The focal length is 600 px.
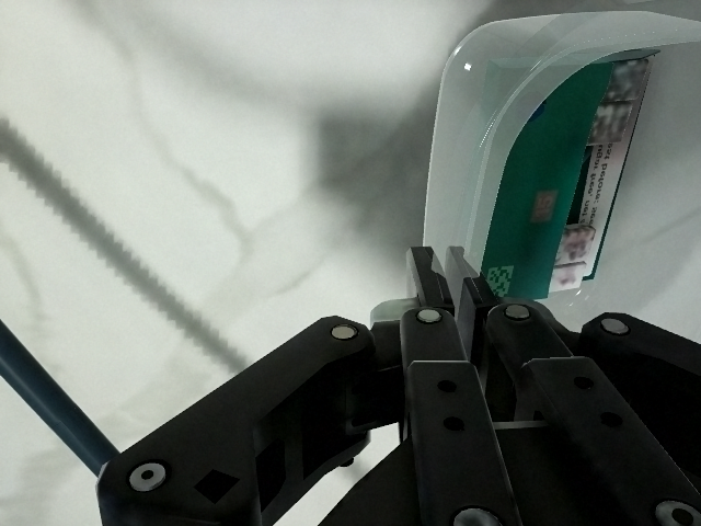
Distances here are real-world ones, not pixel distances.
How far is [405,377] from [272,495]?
0.104 ft

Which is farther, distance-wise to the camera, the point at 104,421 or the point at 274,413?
the point at 104,421

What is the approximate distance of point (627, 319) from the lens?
0.407ft

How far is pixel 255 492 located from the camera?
0.273ft

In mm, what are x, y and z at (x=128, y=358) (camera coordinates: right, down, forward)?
(-87, 38, 237)

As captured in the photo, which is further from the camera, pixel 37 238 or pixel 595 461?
pixel 37 238

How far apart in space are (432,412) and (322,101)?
12.9 centimetres

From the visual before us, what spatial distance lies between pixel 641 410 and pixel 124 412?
0.204 metres

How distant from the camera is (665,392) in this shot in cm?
12.1

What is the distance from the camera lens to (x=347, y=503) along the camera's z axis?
0.282 ft

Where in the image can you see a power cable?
[16, 359]

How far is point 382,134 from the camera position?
0.671 ft

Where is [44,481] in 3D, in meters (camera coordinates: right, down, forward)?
(-0.136, 0.097, 0.266)

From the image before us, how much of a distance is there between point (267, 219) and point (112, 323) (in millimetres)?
72

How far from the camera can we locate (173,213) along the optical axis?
0.205 meters

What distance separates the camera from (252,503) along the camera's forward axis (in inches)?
3.22

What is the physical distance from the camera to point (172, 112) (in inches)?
7.32
